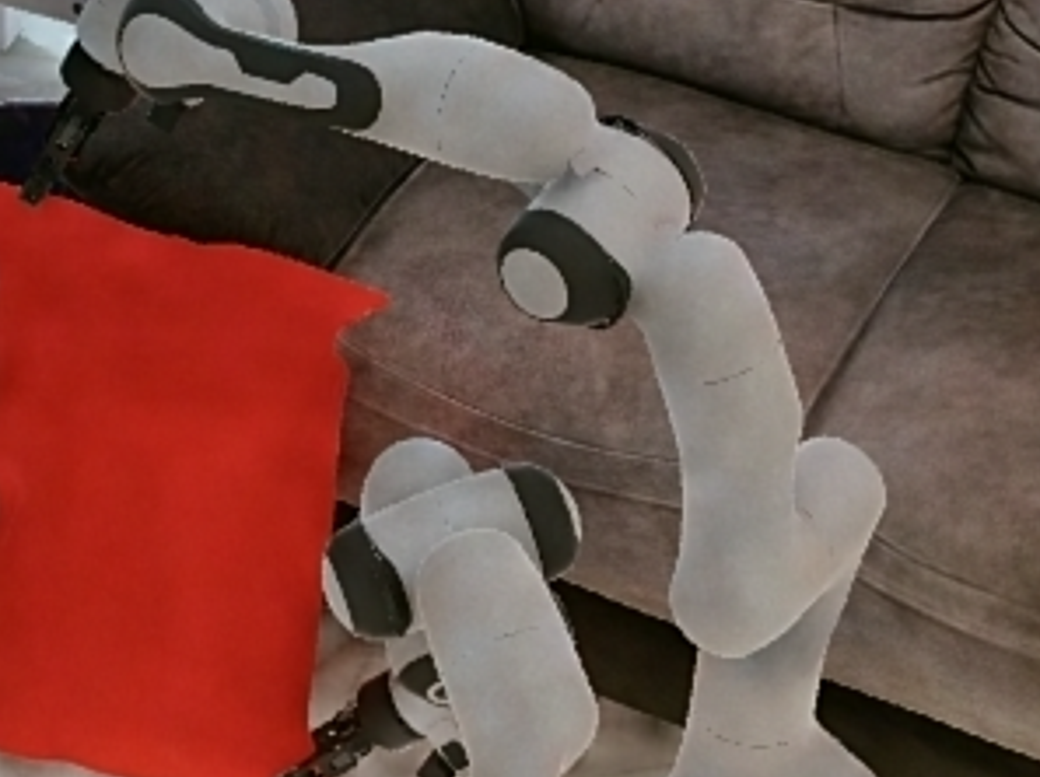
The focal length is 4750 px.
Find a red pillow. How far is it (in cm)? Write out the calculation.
Pixel: (180, 652)
Edges: (119, 776), (179, 238)
Size in the image = √((179 − 119)² + (776 − 238)²) = 541 px
Actual size ≈ 53.6 cm
Distance from the camera = focal length × actual size ÷ size in the image = 4750 × 53.6 ÷ 541 = 470.6 cm
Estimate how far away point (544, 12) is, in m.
4.777
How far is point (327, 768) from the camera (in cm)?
445.5
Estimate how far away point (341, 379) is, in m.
4.406
